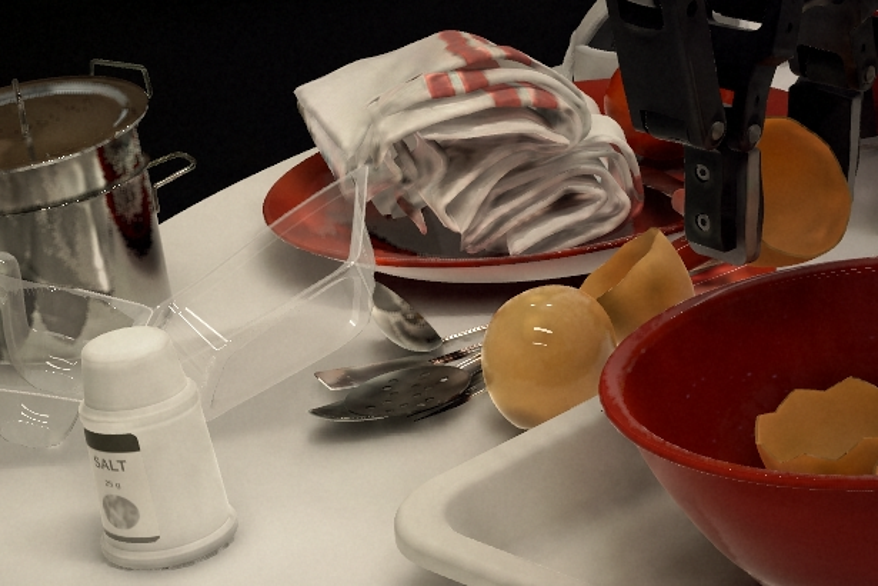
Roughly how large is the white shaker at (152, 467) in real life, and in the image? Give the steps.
True span ≈ 7.8 cm
Endpoints: (118, 328), (177, 564)
Span in the image = √((177 − 118)² + (564 − 328)²) = 243 px
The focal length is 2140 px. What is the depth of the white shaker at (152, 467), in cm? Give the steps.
Depth = focal length × true span / span in the image = 2140 × 7.8 / 243 = 68.7 cm
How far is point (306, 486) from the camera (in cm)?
73.0
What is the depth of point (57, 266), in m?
0.867
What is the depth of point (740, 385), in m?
0.664
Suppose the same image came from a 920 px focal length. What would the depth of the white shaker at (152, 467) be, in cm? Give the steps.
Depth = focal length × true span / span in the image = 920 × 7.8 / 243 = 29.5 cm
